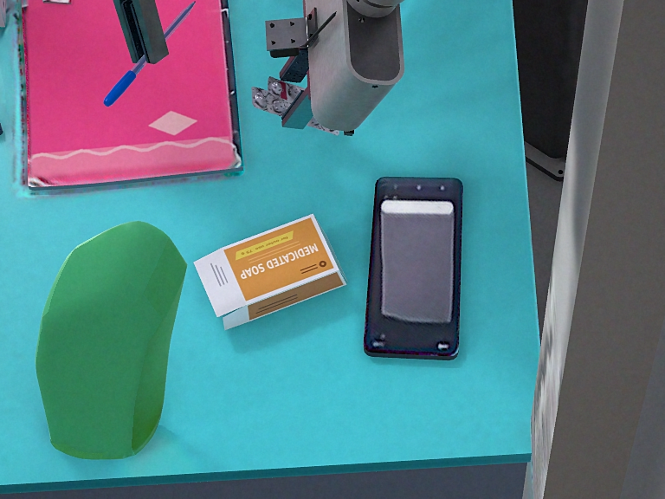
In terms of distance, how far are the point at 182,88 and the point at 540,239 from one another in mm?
918

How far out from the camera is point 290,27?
1.858 metres

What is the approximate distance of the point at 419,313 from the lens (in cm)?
192.1

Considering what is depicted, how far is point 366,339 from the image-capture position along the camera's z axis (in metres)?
1.912

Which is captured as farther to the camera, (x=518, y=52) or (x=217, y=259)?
(x=518, y=52)

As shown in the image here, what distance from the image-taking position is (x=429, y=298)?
1.927m

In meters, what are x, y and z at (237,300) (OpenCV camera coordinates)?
(-0.079, 0.042, 1.905)

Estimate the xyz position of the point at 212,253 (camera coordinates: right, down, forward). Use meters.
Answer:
(-0.101, 0.003, 1.926)

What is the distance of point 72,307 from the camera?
174.7 centimetres

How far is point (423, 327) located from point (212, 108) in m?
0.283

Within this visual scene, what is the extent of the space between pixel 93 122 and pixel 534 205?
0.975 meters

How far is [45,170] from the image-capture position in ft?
6.544

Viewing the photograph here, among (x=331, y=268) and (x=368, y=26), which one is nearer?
(x=368, y=26)

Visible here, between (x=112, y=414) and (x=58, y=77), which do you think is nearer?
(x=112, y=414)

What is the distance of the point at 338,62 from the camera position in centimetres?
178.4

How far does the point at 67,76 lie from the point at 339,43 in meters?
0.349

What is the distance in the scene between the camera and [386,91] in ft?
5.858
